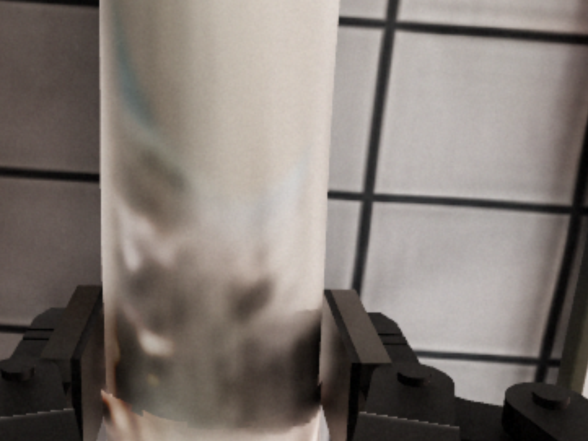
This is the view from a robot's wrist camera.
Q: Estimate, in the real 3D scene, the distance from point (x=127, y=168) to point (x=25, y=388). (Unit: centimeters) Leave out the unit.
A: 3.9
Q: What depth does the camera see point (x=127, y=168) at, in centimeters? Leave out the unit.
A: 12.5
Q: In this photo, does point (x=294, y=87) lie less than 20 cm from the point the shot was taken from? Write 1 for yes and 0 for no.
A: 1
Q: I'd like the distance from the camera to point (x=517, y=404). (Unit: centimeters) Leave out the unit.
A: 11.1
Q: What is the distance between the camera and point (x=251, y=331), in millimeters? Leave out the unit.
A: 130
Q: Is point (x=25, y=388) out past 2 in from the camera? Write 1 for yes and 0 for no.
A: 1
